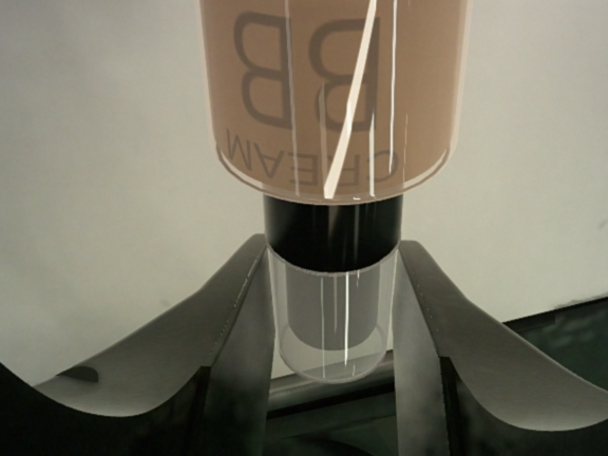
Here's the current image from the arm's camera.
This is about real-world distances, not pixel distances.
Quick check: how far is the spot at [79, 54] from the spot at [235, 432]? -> The straight-line distance between the spot at [79, 54] and the spot at [235, 432] is 140 millimetres.
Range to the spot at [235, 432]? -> From the viewpoint of this photo, the spot at [235, 432] is 104 millimetres away.
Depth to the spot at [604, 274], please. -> The estimated depth of the spot at [604, 274] from the camera is 252 millimetres.
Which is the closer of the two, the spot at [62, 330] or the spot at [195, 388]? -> The spot at [62, 330] and the spot at [195, 388] differ in depth, and the closer of them is the spot at [195, 388].
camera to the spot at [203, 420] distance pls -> The camera sees the spot at [203, 420] at a depth of 80 millimetres.
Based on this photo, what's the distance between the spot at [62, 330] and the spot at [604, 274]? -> Measured point to point, the spot at [62, 330] and the spot at [604, 274] are 188 millimetres apart.
